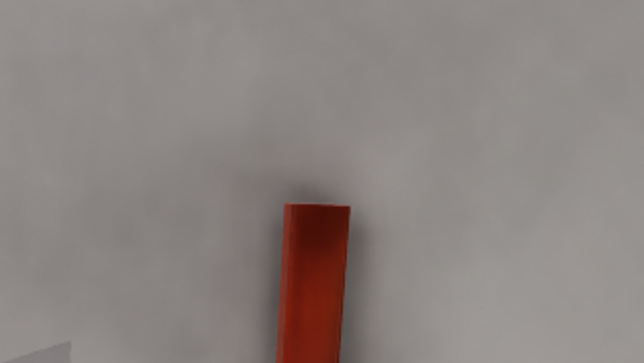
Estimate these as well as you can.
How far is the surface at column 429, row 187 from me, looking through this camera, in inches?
6.9 in

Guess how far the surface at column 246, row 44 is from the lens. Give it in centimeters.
16.4 cm

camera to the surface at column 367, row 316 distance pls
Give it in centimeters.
17.0 cm

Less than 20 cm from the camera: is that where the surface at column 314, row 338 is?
yes

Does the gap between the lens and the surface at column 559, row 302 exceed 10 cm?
yes

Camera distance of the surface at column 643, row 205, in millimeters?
190 mm

